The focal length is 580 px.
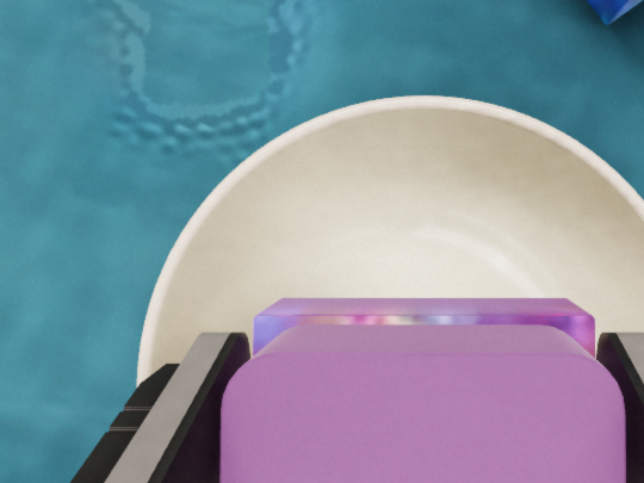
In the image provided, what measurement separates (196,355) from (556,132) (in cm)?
8.1

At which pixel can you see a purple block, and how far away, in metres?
(383,395), 0.086 metres

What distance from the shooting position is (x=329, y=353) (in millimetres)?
87

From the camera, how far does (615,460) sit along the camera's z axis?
3.16 inches

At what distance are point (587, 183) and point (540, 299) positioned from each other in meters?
0.030

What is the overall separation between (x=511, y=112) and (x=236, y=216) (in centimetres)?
6.6

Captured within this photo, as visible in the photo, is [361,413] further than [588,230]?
No

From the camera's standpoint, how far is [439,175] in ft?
0.494

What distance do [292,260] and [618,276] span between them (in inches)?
3.31

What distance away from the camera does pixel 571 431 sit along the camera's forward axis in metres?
0.081

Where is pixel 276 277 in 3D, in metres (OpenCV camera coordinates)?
(-0.011, 0.009, 0.161)

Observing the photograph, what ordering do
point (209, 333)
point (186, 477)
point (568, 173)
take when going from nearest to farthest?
point (186, 477) < point (209, 333) < point (568, 173)

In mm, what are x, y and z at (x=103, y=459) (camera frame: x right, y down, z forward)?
(-28, 28, 85)

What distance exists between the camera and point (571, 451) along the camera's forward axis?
0.267 feet

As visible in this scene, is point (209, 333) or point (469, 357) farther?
point (209, 333)

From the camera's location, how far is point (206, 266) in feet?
0.461

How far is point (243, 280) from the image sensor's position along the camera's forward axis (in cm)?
15.4

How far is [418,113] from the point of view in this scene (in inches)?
4.93
